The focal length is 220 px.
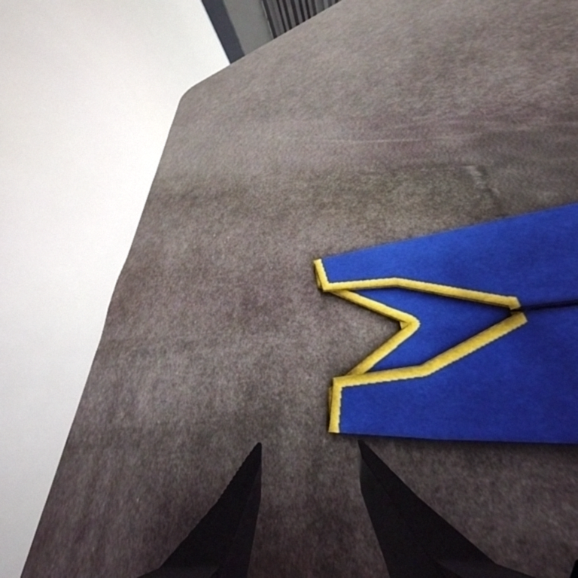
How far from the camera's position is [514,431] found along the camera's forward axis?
0.458 feet

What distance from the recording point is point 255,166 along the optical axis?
371mm

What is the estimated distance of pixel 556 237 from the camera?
0.172 metres

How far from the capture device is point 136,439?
0.243 meters

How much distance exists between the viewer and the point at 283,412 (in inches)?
7.91

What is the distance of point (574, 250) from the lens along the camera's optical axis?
0.540 feet

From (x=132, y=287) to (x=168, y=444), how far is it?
24.4 centimetres

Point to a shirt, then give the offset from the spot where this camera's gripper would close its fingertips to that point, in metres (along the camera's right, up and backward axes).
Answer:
(493, 288), offset (0.150, 0.083, -0.060)

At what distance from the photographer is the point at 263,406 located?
209mm

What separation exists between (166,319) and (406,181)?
34.8 cm

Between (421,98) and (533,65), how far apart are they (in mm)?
113

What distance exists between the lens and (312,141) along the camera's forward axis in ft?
1.126

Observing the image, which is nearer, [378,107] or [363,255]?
[363,255]

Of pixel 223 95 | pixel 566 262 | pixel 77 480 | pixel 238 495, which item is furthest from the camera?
pixel 223 95

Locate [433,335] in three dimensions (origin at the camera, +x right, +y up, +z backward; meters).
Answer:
(0.118, -0.038, -0.179)

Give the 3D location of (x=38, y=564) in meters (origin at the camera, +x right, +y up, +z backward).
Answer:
(-0.256, -0.282, -0.226)

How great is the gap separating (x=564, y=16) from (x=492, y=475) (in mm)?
509

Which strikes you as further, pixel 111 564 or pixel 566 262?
pixel 111 564
